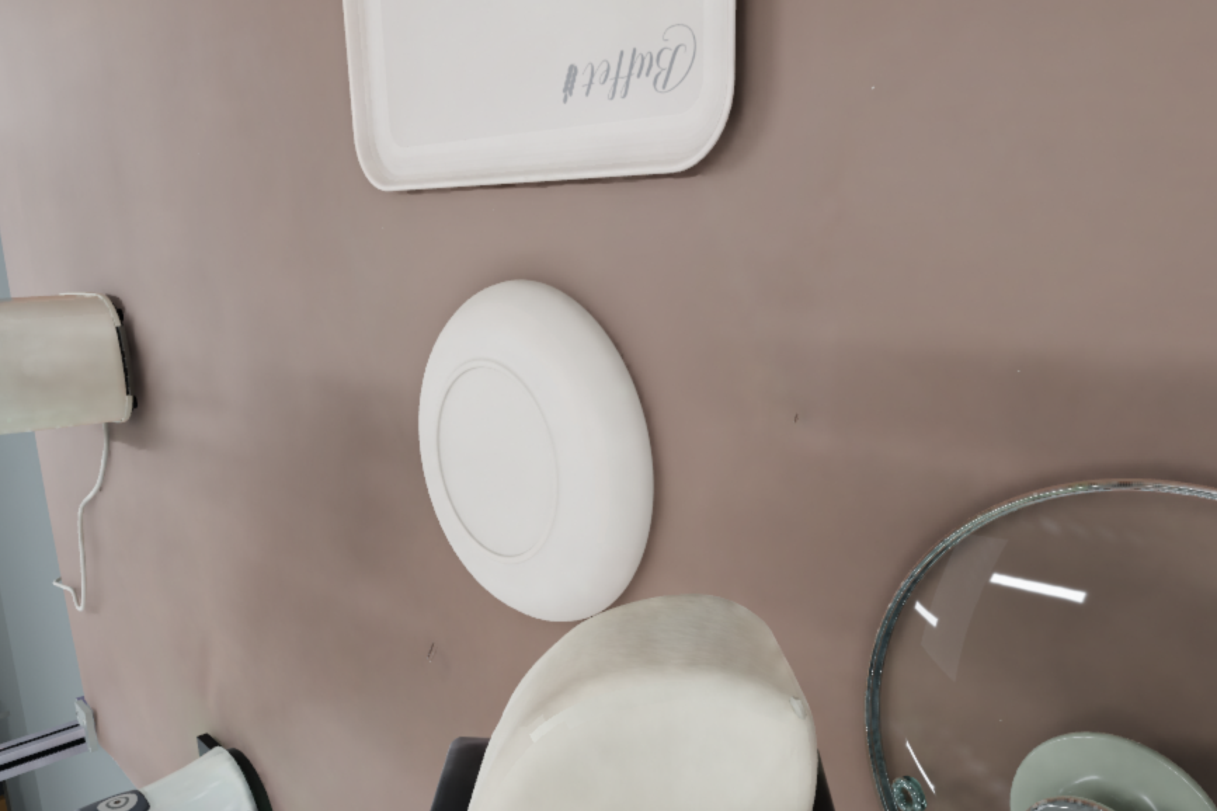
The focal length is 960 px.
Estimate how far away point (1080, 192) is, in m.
0.317
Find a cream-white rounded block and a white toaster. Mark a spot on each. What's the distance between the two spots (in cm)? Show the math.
Cream-white rounded block: pixel (647, 709), depth ≈ 10.8 cm
White toaster: pixel (9, 344), depth ≈ 93.2 cm
Difference in the image plane ≈ 63.9 cm
Depth difference = 93.2 − 10.8 = 82.4 cm
Total distance = √(difference in the image plane² + depth difference²) = √(63.9² + 82.4²) = 104.3 cm
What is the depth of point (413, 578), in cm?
68.2
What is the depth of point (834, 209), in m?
0.384
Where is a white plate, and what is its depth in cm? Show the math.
Position in the image: (493, 452)
Opposite edges: (494, 284), (578, 619)
Span in the image = √((578 − 494)² + (619 − 284)²) = 345 px
Physical span ≈ 18.9 cm
Depth = focal length × physical span ÷ span in the image = 960 × 18.9 ÷ 345 = 52.6 cm
